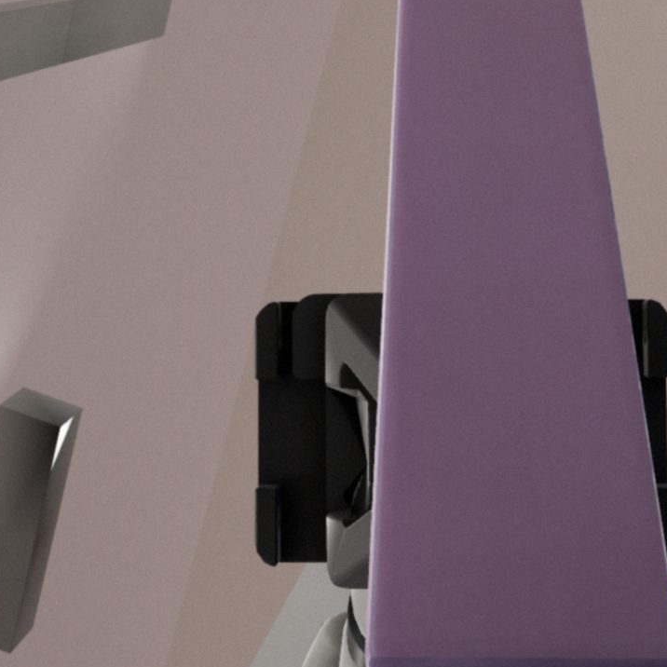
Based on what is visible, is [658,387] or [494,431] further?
[658,387]

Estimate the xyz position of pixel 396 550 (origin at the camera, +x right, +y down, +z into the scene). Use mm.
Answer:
(4, 14, 89)

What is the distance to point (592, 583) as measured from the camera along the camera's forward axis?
8.7cm

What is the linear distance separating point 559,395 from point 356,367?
0.200m

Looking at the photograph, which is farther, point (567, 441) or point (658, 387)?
point (658, 387)

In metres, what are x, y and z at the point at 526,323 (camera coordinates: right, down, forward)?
(0.015, -0.001, 0.103)

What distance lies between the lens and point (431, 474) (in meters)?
0.094

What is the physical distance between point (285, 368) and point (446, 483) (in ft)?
0.835

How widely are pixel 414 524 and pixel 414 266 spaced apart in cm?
2.5

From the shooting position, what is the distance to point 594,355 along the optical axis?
10.0 centimetres

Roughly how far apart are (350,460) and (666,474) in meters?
0.082

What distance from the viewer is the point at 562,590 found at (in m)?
0.086

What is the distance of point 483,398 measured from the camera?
0.322ft

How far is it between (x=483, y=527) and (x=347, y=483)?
0.755ft

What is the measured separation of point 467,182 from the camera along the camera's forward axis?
11.6 centimetres

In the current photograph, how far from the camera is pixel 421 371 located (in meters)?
0.100

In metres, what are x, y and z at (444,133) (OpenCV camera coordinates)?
(0.010, -0.018, 0.121)

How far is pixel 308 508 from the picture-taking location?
347 millimetres

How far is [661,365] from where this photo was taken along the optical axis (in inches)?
13.11

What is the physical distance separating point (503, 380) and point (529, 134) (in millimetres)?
30
